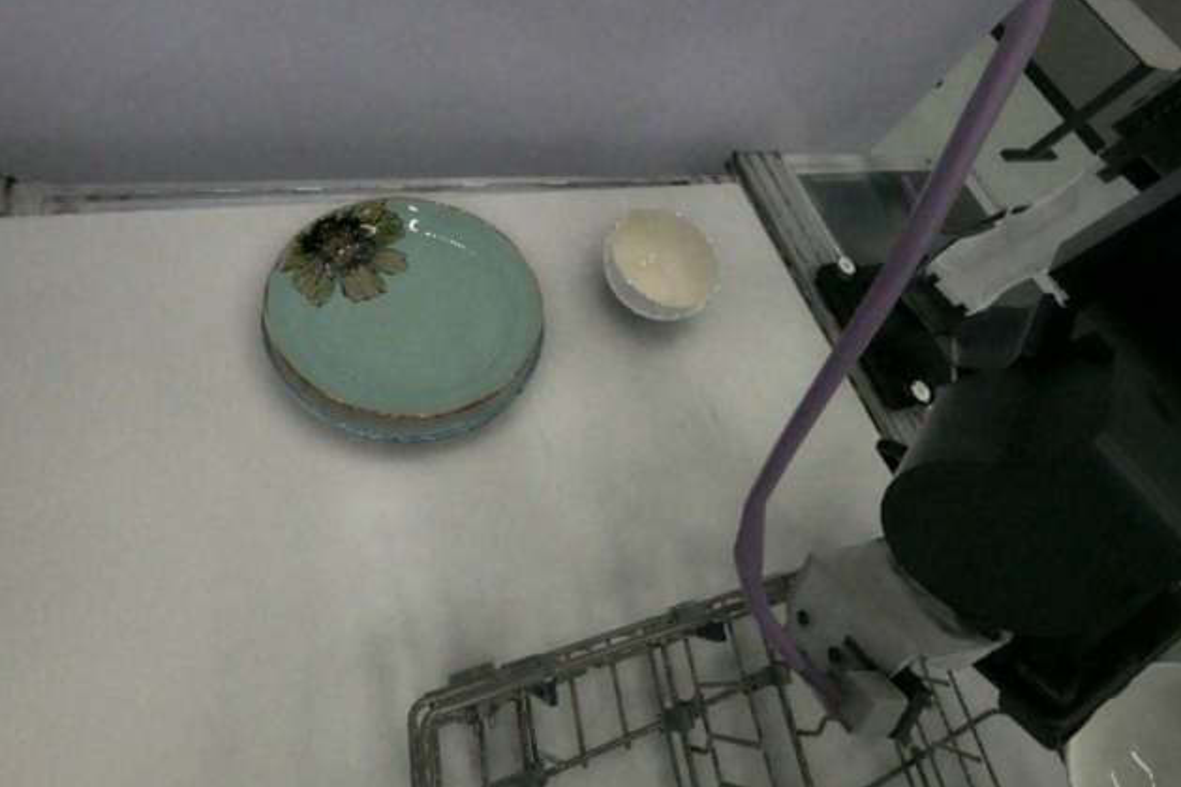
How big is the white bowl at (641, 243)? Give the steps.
Physical span ≈ 12.1 cm
Edges: (610, 231), (711, 298)
Span in pixels = sqrt((711 - 610)^2 + (298 - 231)^2) = 121 px
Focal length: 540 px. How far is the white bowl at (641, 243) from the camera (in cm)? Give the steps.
Depth = focal length * physical span / span in pixels = 540 * 12.1 / 121 = 54.0 cm
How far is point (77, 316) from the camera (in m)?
0.370
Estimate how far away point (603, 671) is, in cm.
39.3
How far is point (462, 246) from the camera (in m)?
0.486
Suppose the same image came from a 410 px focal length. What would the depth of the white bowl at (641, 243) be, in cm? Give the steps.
Depth = focal length * physical span / span in pixels = 410 * 12.1 / 121 = 41.0 cm
